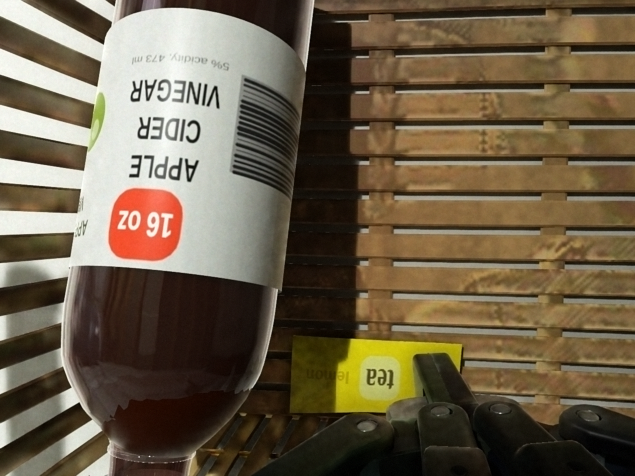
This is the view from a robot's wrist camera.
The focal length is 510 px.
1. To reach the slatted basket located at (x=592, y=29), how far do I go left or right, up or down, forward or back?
right by 5.8 centimeters; up by 12.0 centimeters; forward by 3.0 centimeters
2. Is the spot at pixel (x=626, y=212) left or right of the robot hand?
right
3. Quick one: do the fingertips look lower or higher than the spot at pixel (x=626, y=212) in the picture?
lower
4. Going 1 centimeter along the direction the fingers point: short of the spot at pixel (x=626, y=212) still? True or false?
true
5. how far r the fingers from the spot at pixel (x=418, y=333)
2.9 centimeters
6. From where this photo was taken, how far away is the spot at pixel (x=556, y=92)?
18.3 centimeters
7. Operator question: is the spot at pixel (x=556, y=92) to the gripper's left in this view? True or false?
false
